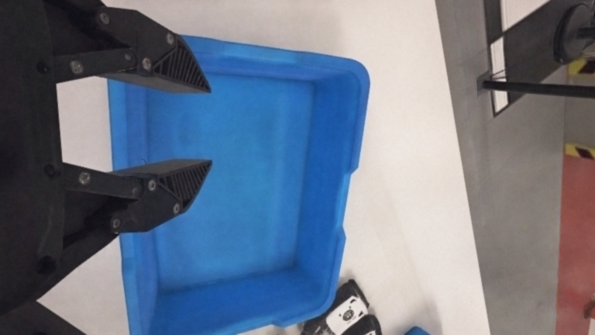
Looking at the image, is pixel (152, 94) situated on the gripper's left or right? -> left
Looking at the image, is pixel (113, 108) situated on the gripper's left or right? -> left
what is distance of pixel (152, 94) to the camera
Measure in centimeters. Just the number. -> 29.6
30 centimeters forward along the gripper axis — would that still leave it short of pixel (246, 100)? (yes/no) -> no
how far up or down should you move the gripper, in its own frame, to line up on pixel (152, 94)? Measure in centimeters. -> up: 3.4
